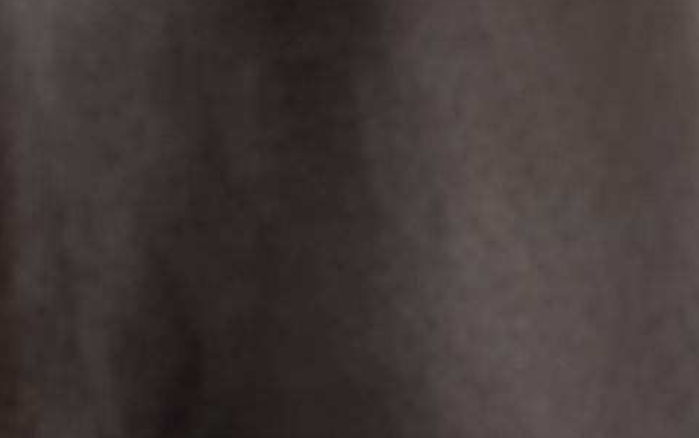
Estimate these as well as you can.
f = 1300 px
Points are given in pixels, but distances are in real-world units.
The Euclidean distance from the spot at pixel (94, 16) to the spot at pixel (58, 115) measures 3 mm.
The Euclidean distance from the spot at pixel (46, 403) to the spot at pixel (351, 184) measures 13 mm.
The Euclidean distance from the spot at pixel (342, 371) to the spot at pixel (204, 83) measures 10 mm.
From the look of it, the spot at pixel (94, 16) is 39 mm from the camera.
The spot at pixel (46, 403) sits 43 mm from the camera.
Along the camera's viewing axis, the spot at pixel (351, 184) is 39 mm out.
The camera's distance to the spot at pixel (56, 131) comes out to 40 mm.
